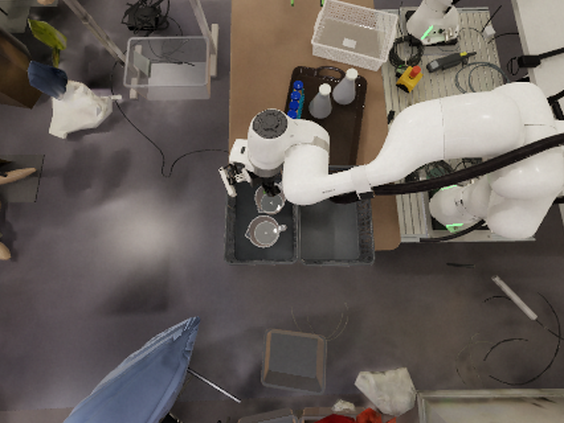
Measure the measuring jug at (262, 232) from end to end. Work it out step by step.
Actual size ≈ 10.4 cm
Endpoints: (254, 243), (273, 218)
Size in pixels = √((273 − 254)² + (243 − 218)²) = 31 px
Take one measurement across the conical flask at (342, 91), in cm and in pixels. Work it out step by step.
Actual size ≈ 9.8 cm
Endpoints: (342, 104), (344, 78)
Size in pixels = √((344 − 342)² + (104 − 78)²) = 26 px
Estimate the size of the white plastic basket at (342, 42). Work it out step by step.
Actual size ≈ 30.0 cm
Endpoints: (315, 25), (392, 44)
Size in pixels = √((392 − 315)² + (44 − 25)²) = 79 px
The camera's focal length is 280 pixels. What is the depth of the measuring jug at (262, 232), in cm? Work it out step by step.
Depth = focal length × actual size / size in pixels = 280 × 10.4 / 31 = 93.9 cm
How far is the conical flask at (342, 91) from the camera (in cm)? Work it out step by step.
Depth = focal length × actual size / size in pixels = 280 × 9.8 / 26 = 105.5 cm
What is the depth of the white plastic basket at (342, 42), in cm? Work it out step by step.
Depth = focal length × actual size / size in pixels = 280 × 30.0 / 79 = 106.3 cm
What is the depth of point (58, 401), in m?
1.62
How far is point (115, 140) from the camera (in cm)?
198.1
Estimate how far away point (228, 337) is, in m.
1.69
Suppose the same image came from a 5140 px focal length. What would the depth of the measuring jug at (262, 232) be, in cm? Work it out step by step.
Depth = focal length × actual size / size in pixels = 5140 × 10.4 / 31 = 1724.4 cm
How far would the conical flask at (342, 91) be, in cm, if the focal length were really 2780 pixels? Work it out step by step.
Depth = focal length × actual size / size in pixels = 2780 × 9.8 / 26 = 1047.8 cm
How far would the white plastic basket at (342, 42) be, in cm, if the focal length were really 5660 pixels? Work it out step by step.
Depth = focal length × actual size / size in pixels = 5660 × 30.0 / 79 = 2149.4 cm
